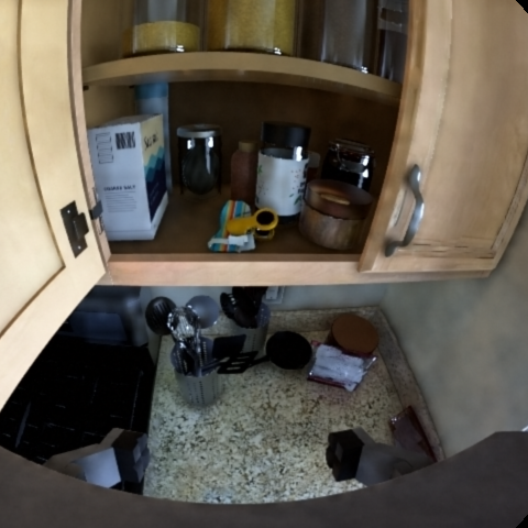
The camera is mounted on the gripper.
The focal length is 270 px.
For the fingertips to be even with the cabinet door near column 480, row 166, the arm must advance 12.8 centimeters.
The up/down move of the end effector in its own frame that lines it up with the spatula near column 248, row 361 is 8.2 centimeters down.
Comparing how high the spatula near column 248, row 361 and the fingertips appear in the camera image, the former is higher.
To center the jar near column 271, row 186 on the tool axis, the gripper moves 5.0 centimeters right and 21.1 centimeters up.
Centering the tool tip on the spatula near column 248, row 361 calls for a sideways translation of 2.4 centimeters right.
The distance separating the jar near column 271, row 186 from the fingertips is 33.7 centimeters.
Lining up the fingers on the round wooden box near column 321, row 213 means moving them 11.8 centimeters right and 16.7 centimeters up.
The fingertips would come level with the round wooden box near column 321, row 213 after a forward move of 24.2 centimeters.
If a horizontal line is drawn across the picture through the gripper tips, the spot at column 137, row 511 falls below it.
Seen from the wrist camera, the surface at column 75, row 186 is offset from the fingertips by 17.0 centimeters left.
